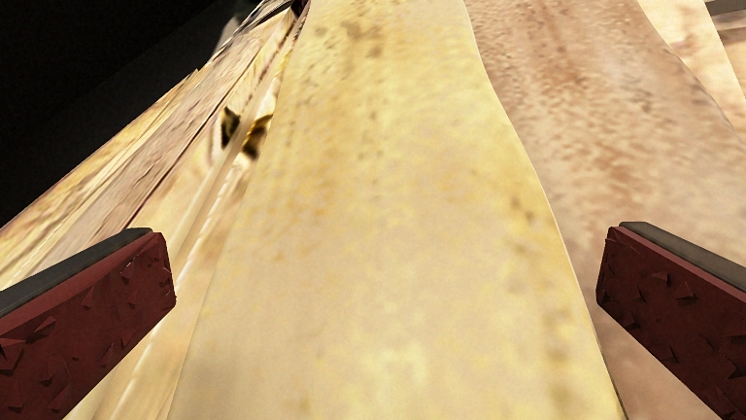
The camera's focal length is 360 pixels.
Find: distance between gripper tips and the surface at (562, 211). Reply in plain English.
7.1 centimeters in a straight line.

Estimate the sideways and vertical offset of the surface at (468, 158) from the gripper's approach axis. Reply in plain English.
To center the surface at (468, 158) on the tool axis, the gripper moves 2.3 centimeters right and 1.7 centimeters up.

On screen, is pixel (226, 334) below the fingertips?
Yes.

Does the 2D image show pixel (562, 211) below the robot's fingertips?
No.

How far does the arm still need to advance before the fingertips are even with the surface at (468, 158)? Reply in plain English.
That'd be 2.9 centimeters.

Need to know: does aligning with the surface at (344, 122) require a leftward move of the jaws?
yes

